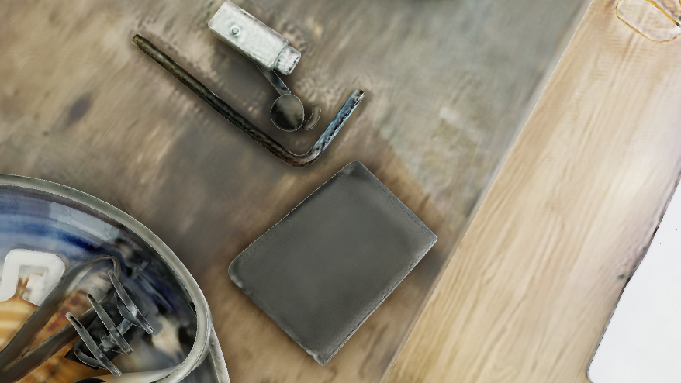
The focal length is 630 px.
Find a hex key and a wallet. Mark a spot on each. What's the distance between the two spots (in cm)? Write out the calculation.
Hex key: at (347, 111), depth ≈ 41.0 cm
Wallet: at (333, 287), depth ≈ 37.2 cm
Gap in the image plane ≈ 10.7 cm
Depth gap = 41.0 − 37.2 = 3.8 cm
Distance = √(gap in the image plane² + depth gap²) = √(10.7² + 3.8²) = 11.4 cm
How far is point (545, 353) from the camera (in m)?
1.166
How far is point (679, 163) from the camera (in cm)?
127.0
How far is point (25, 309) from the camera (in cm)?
35.7
